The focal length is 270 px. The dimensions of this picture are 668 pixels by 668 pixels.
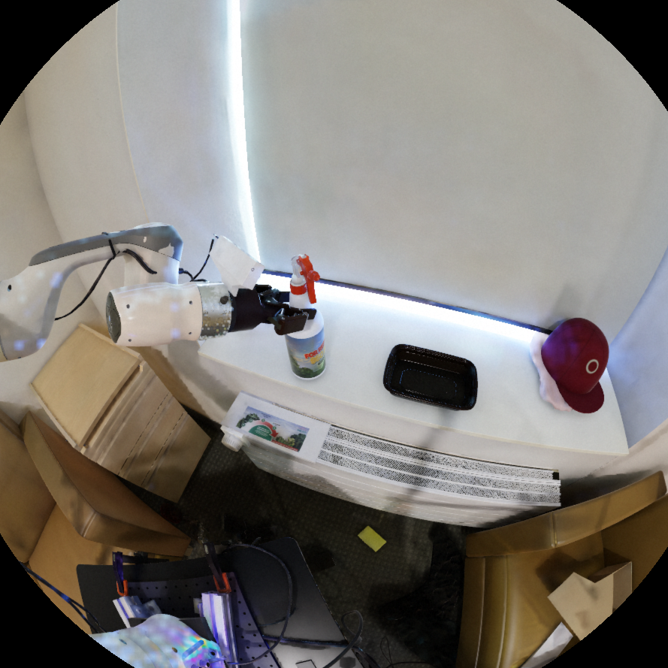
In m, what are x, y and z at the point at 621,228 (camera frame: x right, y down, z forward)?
(0.734, -0.266, 0.373)

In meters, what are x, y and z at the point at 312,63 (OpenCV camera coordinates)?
(-0.052, -0.624, 0.405)

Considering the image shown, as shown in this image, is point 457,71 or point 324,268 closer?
point 457,71

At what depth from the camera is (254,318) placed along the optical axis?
412mm

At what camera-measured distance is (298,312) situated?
0.468m

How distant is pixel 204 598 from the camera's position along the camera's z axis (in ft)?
0.892

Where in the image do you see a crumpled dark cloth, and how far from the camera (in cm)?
(431, 610), 67.4 cm

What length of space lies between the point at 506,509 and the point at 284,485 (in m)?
0.954

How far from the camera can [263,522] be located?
100.5 cm

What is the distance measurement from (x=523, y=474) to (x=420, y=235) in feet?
2.410

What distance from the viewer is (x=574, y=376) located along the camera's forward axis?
1.659ft

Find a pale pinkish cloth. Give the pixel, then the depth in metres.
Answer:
(549,386), 0.554 metres

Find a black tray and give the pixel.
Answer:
[421,368]

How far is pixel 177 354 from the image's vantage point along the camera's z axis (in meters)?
0.834

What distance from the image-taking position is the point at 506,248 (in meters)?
0.569

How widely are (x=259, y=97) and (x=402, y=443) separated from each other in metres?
1.007

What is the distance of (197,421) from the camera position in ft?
4.447

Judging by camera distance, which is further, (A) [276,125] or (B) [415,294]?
(B) [415,294]

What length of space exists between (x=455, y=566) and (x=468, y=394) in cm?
95.4

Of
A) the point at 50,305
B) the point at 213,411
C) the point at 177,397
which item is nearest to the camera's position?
the point at 50,305
